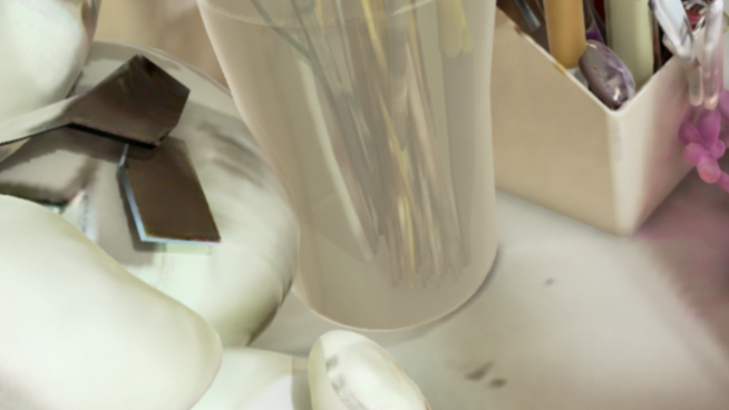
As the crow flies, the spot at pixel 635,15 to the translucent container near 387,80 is 5 inches.
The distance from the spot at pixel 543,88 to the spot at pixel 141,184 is 7 inches.
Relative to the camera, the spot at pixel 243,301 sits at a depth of 14 inches.
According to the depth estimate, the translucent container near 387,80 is 13 inches from the camera.
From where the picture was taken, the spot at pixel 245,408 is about 13 inches away.
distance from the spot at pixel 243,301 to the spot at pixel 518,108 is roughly 6 inches
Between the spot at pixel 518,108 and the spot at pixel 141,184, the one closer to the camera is the spot at pixel 141,184.
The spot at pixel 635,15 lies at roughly 16 inches from the camera.
